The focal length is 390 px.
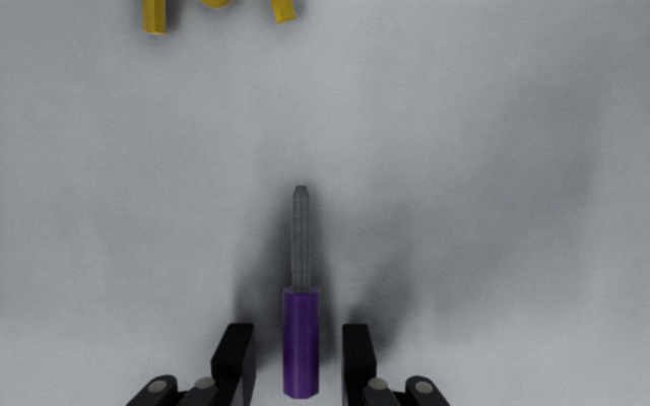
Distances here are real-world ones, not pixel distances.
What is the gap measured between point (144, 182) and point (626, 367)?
0.504 ft

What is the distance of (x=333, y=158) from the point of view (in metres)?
0.11

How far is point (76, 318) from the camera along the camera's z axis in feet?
0.38

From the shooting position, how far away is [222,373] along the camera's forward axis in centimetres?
9.5

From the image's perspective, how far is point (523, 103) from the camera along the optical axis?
10.7 centimetres

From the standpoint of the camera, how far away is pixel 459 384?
12.0cm

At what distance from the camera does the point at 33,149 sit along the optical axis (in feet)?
0.36

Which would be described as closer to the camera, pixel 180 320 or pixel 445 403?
pixel 445 403

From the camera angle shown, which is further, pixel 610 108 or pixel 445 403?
pixel 610 108

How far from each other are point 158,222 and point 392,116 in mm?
73

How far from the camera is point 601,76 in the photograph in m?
0.11

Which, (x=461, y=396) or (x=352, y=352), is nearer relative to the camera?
(x=352, y=352)

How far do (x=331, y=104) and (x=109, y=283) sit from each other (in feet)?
0.27

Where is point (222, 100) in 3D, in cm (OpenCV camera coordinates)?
(-2.8, -2.8, 10.7)

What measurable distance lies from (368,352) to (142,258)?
0.227 feet

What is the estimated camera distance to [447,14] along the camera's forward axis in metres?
0.10

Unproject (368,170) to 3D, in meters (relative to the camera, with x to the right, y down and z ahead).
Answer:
(0.012, -0.009, 0.110)
